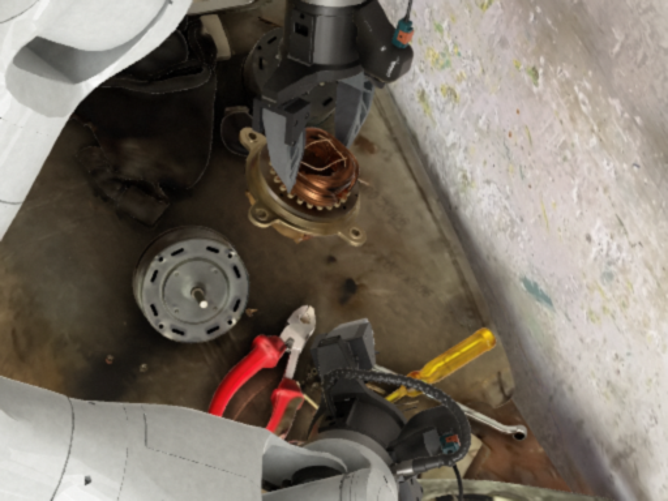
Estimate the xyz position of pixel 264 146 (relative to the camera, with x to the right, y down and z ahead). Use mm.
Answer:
(-58, -86, 2230)

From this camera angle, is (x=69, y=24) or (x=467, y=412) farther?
(x=467, y=412)

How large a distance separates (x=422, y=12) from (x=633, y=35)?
0.305m

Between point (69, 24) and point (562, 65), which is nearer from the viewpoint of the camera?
point (69, 24)

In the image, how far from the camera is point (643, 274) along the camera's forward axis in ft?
7.155

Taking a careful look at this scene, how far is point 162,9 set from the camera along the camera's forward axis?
1.522 metres

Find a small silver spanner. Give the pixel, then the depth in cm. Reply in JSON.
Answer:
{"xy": [479, 416], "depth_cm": 226.5}

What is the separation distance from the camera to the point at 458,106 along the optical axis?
2.352 meters

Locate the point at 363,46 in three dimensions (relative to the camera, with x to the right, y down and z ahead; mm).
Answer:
(23, -162, 2120)

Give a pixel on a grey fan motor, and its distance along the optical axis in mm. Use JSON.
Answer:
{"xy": [178, 270], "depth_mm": 2196}

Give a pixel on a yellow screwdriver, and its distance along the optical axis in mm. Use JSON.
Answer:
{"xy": [479, 339], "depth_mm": 2277}

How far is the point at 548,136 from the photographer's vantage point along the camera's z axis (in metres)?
2.245

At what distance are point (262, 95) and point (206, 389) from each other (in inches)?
10.35

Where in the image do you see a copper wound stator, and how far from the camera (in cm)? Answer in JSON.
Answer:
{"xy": [318, 175], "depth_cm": 220.0}

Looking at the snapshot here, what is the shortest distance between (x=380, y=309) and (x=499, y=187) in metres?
0.150

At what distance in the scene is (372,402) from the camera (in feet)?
6.039

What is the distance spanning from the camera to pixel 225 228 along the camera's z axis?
231.2 cm

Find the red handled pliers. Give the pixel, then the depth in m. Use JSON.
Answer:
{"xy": [266, 347], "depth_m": 2.231}

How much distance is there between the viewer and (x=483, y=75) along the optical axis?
2304 mm

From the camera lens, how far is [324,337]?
6.177 feet

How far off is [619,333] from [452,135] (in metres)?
0.258
